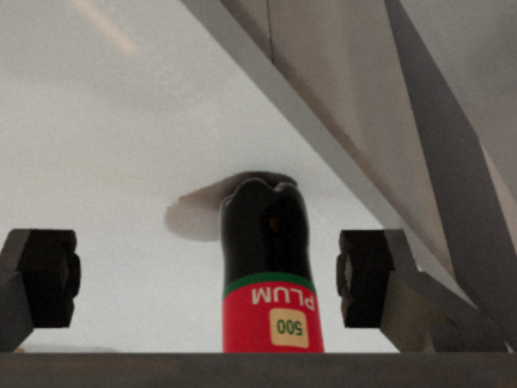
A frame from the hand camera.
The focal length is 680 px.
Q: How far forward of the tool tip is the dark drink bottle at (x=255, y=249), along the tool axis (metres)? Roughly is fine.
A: about 0.21 m
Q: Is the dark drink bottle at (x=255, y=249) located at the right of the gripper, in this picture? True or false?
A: true
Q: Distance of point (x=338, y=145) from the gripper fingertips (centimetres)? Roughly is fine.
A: about 36 cm
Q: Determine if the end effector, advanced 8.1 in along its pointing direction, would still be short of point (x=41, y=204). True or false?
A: true
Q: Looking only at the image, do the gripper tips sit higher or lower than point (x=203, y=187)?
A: lower
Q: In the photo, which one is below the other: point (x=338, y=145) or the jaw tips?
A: the jaw tips
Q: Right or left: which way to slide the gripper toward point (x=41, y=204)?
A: left
